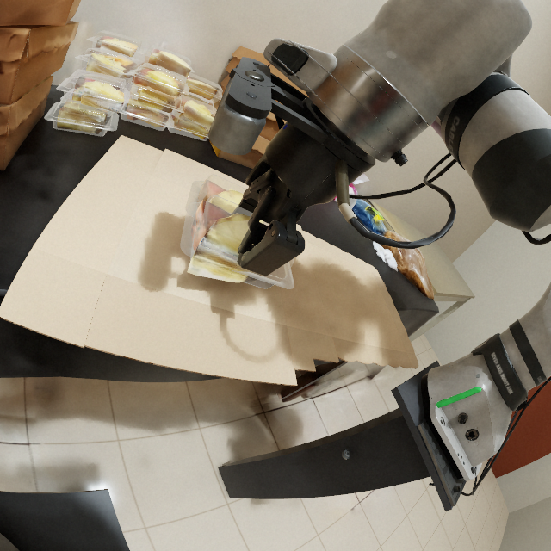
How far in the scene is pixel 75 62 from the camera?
0.387 metres

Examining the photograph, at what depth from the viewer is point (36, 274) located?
18.1 cm

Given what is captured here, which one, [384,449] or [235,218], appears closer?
[235,218]

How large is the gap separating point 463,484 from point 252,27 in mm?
1086

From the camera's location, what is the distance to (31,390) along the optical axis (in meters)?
0.618

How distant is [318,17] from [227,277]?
2.538ft

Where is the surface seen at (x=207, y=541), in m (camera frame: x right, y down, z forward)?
(-0.241, 0.939, 0.612)

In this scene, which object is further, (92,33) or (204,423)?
(204,423)

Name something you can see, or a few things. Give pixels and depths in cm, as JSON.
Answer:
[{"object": "clear plastic food container", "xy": [201, 112], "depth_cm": 50.0}]

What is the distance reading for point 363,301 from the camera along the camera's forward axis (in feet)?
1.636

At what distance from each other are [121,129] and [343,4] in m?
0.696

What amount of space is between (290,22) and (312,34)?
0.259 feet

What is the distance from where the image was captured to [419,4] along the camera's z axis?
0.086 metres

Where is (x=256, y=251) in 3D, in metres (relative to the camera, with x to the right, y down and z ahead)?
(-0.016, -0.019, 0.221)

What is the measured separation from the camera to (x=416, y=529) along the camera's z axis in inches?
39.61

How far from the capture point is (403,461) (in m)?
0.371

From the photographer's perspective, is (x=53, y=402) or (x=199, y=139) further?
(x=53, y=402)

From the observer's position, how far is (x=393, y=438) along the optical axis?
1.296 feet
